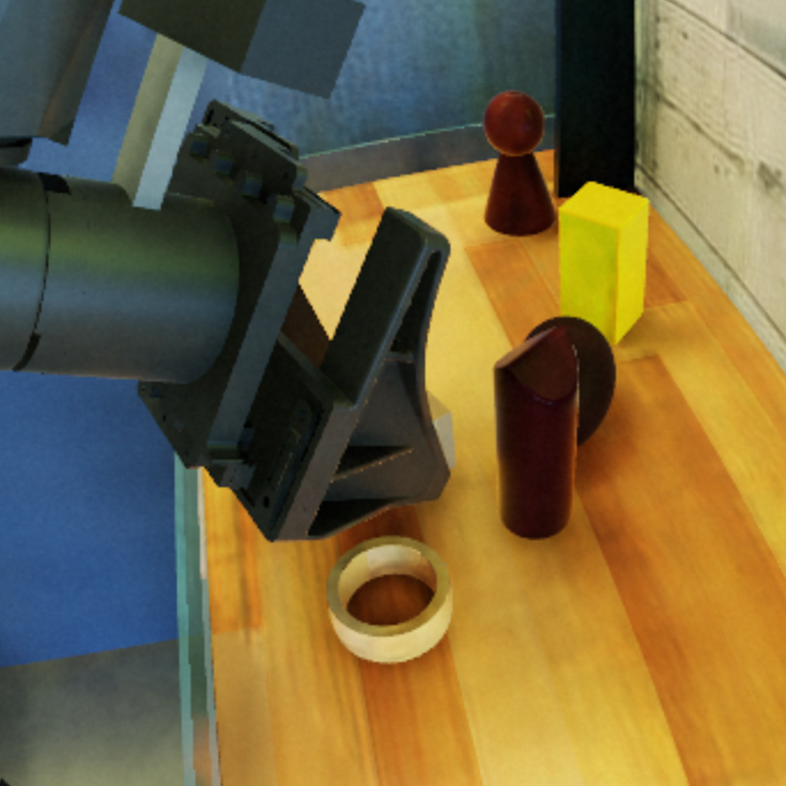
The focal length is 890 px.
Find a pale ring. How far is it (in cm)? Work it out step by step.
Location: (414, 561)
Endpoints: (326, 598), (452, 598)
Apparent span = 452 - 326 = 126 px
Actual span ≈ 4.0 cm
Depth = focal length * actual span / apparent span = 890 * 4.0 / 126 = 28.3 cm
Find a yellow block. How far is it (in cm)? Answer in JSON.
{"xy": [619, 221], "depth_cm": 31.8}
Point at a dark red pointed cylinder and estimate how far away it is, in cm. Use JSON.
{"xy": [543, 401], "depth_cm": 25.4}
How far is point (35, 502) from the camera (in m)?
0.80
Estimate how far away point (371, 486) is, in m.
0.29
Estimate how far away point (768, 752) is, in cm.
23.0
